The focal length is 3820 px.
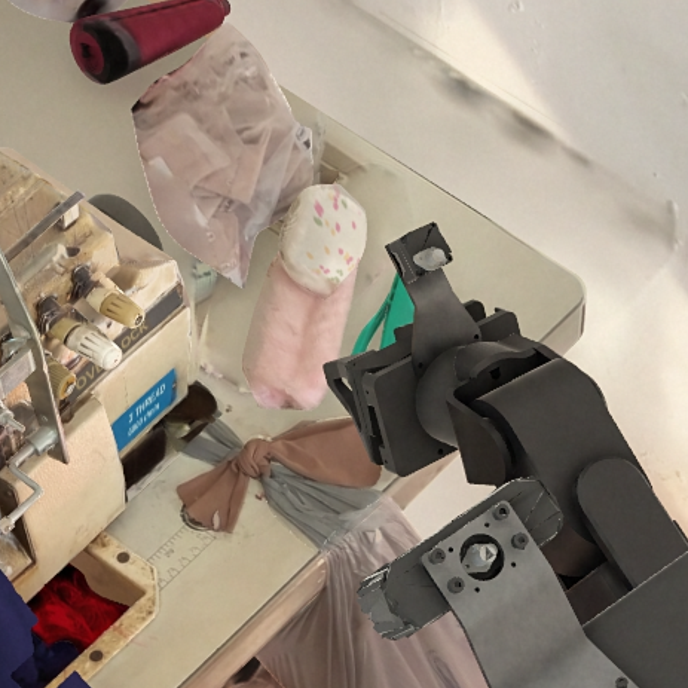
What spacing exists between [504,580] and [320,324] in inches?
26.34

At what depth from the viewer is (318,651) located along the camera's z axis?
2360mm

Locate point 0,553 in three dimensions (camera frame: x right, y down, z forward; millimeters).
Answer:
(-198, 121, 2203)

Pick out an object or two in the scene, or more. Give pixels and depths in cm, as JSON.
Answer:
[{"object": "brown cloth bow", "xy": [324, 464], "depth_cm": 229.4}, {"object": "red thread cone", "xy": [153, 24], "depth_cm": 246.6}]

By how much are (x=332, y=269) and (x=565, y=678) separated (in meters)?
0.70

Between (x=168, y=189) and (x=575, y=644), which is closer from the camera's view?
(x=575, y=644)

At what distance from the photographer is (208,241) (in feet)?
7.82

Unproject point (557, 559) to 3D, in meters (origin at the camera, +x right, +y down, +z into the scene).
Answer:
(0.119, 0.120, 2.120)

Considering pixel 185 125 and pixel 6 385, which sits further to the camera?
pixel 185 125

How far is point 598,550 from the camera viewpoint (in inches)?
82.37

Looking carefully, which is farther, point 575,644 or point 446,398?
point 446,398

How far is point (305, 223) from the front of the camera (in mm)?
2366

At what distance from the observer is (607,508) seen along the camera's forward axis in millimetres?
2081

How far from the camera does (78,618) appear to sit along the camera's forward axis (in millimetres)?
2257

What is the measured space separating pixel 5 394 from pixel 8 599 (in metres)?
0.14

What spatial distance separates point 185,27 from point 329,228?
20.1cm

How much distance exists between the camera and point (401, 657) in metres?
2.37

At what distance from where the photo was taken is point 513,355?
215.1 centimetres
